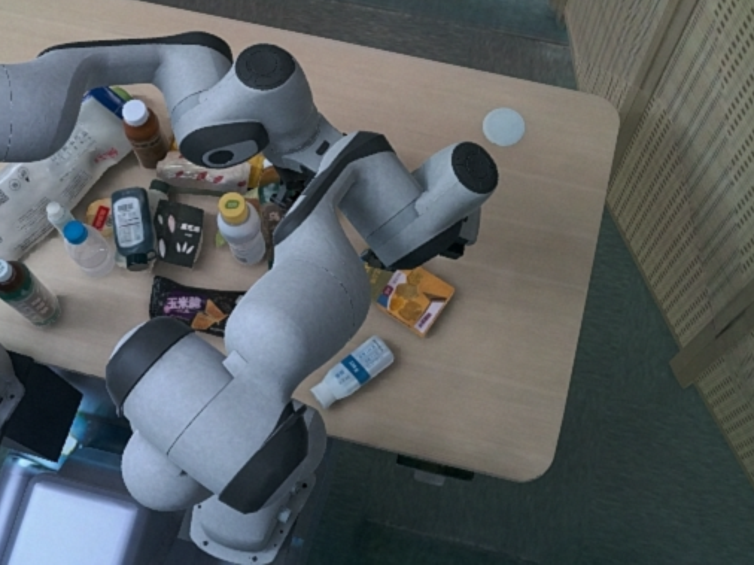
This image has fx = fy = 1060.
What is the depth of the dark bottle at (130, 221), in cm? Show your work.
Real size ≈ 6.3 cm
Endpoints: (113, 224), (151, 219)
Size in pixels = √((151 − 113)² + (224 − 219)²) = 38 px
Distance from the camera = focal length × real size ÷ size in pixels = 1060 × 6.3 ÷ 38 = 175.7 cm
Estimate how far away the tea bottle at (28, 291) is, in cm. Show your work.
Real size ≈ 5.9 cm
Endpoints: (12, 308), (39, 281)
Size in pixels = √((39 − 12)² + (308 − 281)²) = 38 px
Distance from the camera = focal length × real size ÷ size in pixels = 1060 × 5.9 ÷ 38 = 164.6 cm
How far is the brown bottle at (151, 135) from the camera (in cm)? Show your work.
Real size ≈ 6.1 cm
Endpoints: (131, 147), (163, 130)
Size in pixels = √((163 − 131)² + (147 − 130)²) = 36 px
Distance from the camera = focal length × real size ÷ size in pixels = 1060 × 6.1 ÷ 36 = 179.6 cm
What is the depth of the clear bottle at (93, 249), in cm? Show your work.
Real size ≈ 5.9 cm
Endpoints: (76, 263), (105, 241)
Size in pixels = √((105 − 76)² + (263 − 241)²) = 36 px
Distance from the camera = focal length × real size ÷ size in pixels = 1060 × 5.9 ÷ 36 = 173.7 cm
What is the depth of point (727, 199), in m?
1.882
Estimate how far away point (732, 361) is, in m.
2.123
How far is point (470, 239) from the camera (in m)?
1.427
